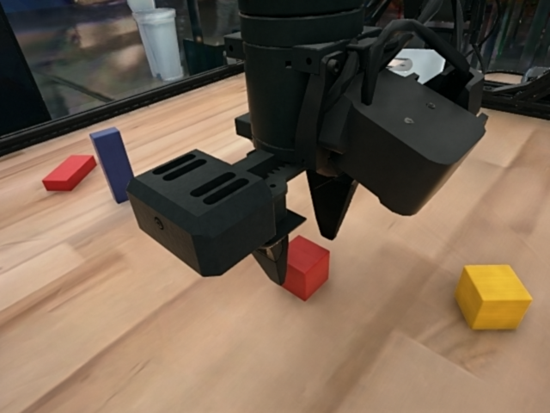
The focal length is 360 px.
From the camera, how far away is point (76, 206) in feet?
1.246

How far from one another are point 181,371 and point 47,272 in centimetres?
16.1

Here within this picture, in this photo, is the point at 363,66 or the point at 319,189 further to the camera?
the point at 319,189

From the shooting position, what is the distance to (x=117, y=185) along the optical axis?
14.52 inches

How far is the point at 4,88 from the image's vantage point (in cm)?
146.0

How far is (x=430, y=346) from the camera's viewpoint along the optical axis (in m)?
0.230

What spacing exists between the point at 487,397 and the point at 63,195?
42.3 cm

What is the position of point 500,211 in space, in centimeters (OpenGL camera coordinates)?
(21.1, -0.4, -33.7)

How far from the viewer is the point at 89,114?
55.4 cm

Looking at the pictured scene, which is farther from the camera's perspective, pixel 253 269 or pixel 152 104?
pixel 152 104

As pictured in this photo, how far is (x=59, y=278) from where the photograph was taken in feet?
0.971

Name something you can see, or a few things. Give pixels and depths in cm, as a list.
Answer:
- purple upright block (121, 174): 36.6 cm
- yellow cube (501, 294): 22.3 cm
- red long block (69, 169): 41.8 cm

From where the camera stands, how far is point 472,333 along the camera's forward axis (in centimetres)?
23.6

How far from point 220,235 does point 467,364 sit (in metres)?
0.183

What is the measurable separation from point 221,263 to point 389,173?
0.075 m

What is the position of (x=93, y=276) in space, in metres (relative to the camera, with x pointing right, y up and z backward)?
(-0.149, -0.057, -0.295)

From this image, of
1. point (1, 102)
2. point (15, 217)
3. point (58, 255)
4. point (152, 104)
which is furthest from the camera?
point (1, 102)

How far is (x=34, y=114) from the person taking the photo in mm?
1558
